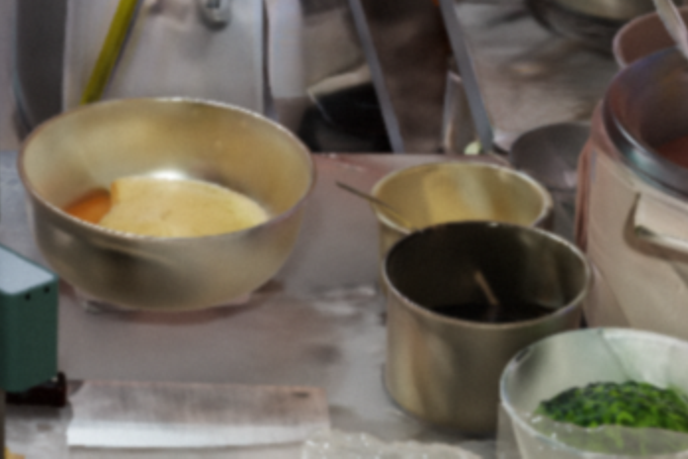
Width of the filled metal bowl seen at column 178, row 218 please. [feet]
0.7 feet
Can you tell how far the steel cleaver seen at column 169, row 416 is from the camera? [feet]
9.5 feet
how far away is the filled metal bowl seen at column 178, row 218 from the camera in this shot
[feet]
10.0 feet
